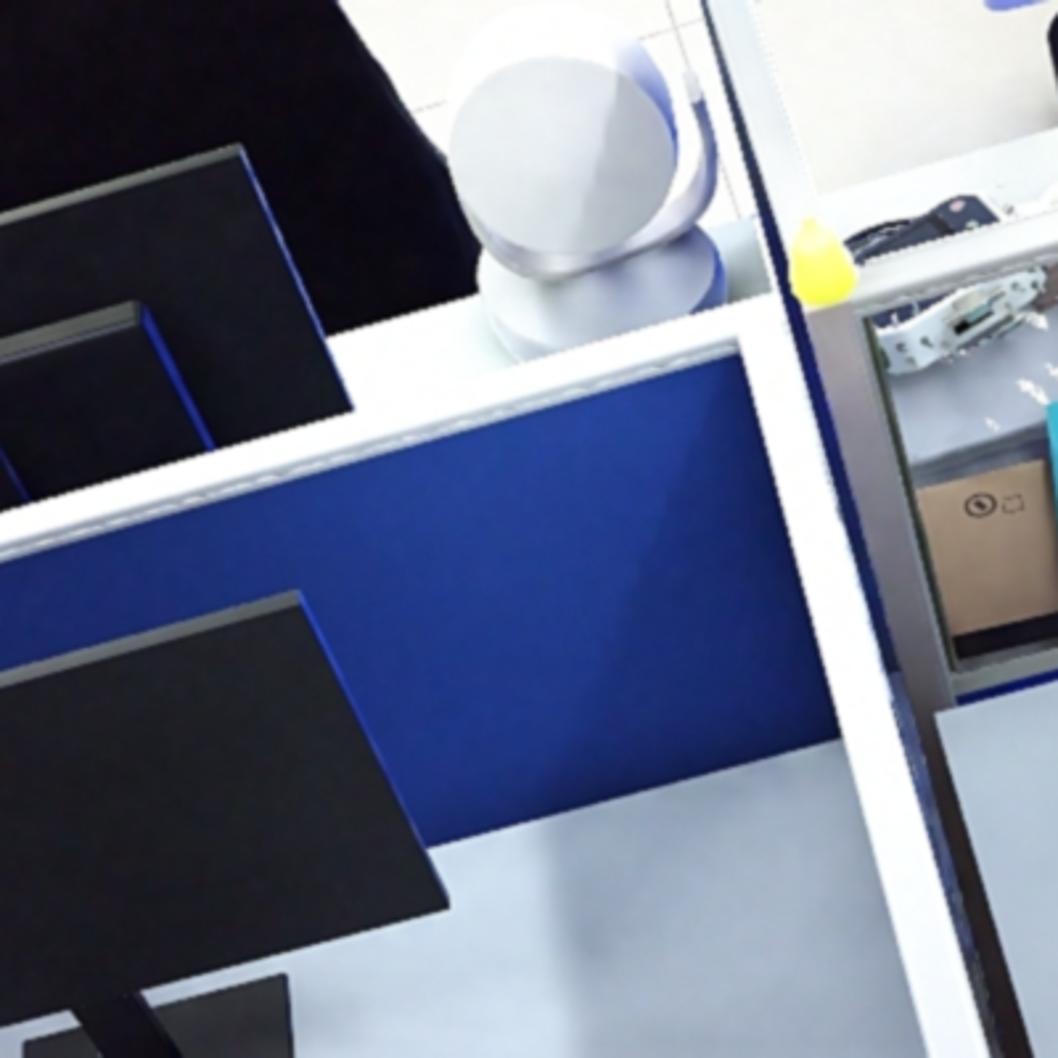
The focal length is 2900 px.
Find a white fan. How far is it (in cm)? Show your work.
Position in the image: (543, 191)
Endpoints: (460, 200), (716, 137)
Apparent span = sqrt((716 - 460)**2 + (200 - 137)**2) = 264 px
True span ~ 23.9 cm
Depth = focal length * true span / apparent span = 2900 * 23.9 / 264 = 262.5 cm
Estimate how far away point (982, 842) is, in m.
2.18
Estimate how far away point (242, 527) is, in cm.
204.0
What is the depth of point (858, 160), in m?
3.86
